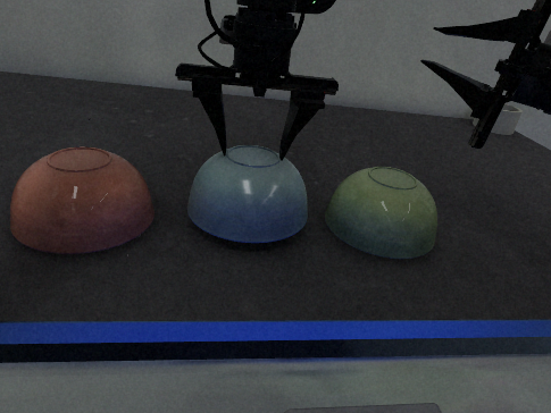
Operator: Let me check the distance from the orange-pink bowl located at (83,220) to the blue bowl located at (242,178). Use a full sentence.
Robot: A straight line from the orange-pink bowl located at (83,220) to the blue bowl located at (242,178) would be 16.2 centimeters long.
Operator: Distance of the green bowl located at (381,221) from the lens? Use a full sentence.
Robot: The camera's distance to the green bowl located at (381,221) comes out to 45.6 centimeters.
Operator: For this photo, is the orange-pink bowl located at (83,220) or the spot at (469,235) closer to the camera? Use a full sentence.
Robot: Comparing how far the orange-pink bowl located at (83,220) and the spot at (469,235) are from the camera, the nearer is the orange-pink bowl located at (83,220).
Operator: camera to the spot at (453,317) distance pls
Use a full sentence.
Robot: By my estimate, the spot at (453,317) is 39.2 centimeters from the camera.
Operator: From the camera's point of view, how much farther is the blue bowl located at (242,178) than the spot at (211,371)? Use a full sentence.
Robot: How much farther the blue bowl located at (242,178) is than the spot at (211,371) from the camera: 11.6 centimeters.
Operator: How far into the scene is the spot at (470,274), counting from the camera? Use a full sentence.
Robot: The range from the camera to the spot at (470,274) is 46.0 centimeters.
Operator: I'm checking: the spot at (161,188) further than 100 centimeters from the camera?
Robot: no
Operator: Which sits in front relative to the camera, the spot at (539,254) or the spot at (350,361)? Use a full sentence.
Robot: Of the spot at (539,254) and the spot at (350,361), the camera is closer to the spot at (350,361).
